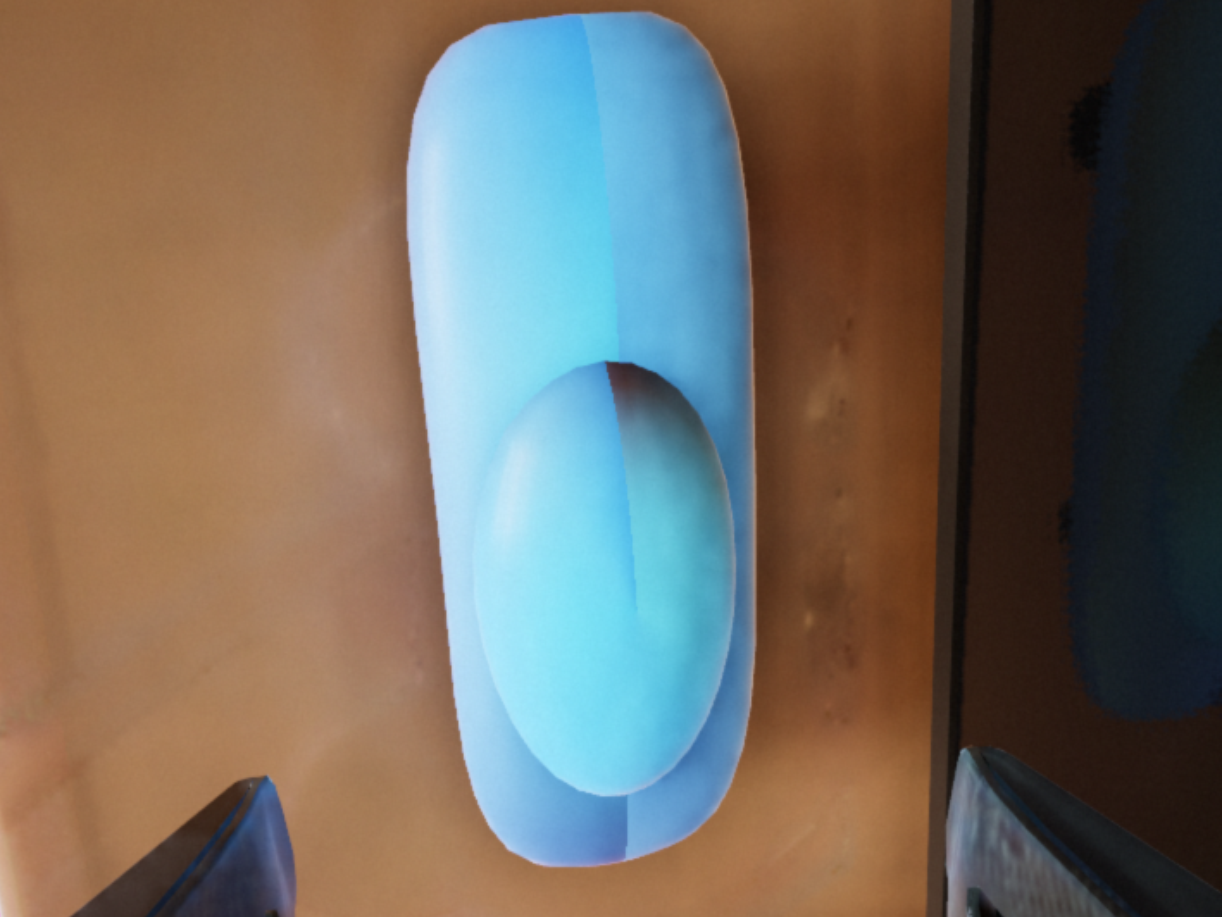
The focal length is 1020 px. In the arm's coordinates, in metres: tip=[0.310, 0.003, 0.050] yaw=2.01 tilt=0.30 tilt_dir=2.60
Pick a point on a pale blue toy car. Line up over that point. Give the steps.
Pale blue toy car: pixel (548, 214)
Spot straight below the gripper: (510, 617)
Offset right in the picture ≈ 0.009 m
Offset up in the picture ≈ 0.052 m
Picture right, in the arm's axes = (cos(yaw), sin(yaw)) = (cos(2.01), sin(2.01)) = (-0.425, 0.905)
Picture up, in the arm's axes = (-sin(yaw), cos(yaw)) = (-0.905, -0.425)
Move = offset right × picture right + offset up × picture up = 0.009 × (-0.425, 0.905) + 0.052 × (-0.905, -0.425) = (-0.051, -0.014) m
Target = tip + move = (0.310, 0.003) + (-0.051, -0.014) = (0.259, -0.011) m
Length of the move = √((-0.051)² + (-0.014)²) = 0.053 m
Lined up before moving (within 0.02 m)? 0.053 ≥ 0.02, so no
